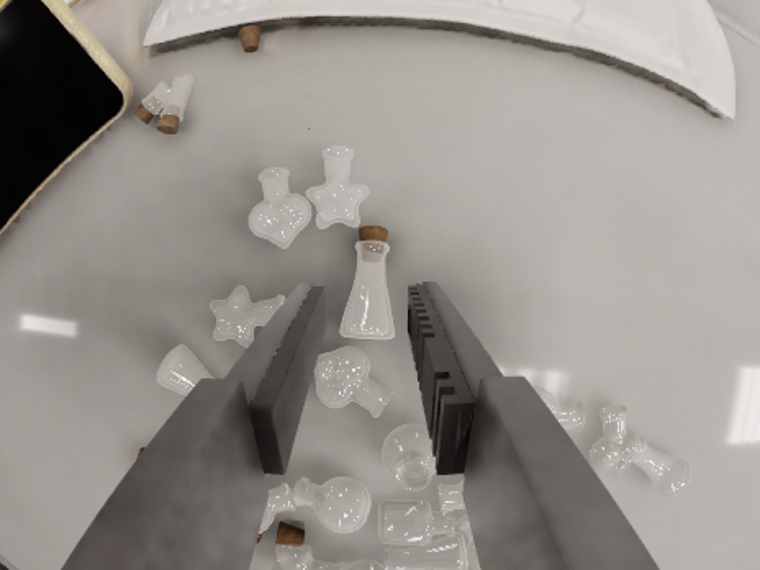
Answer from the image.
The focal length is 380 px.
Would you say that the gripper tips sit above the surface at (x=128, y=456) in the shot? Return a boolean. true
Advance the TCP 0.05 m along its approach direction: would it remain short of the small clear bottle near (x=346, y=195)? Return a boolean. false
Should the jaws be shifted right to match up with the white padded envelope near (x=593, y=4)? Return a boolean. true
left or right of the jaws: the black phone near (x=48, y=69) left
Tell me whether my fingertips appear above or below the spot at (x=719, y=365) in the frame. above
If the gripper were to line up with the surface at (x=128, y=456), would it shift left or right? left
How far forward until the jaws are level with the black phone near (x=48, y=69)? 2 cm
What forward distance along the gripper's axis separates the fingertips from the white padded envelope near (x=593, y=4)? 4 cm
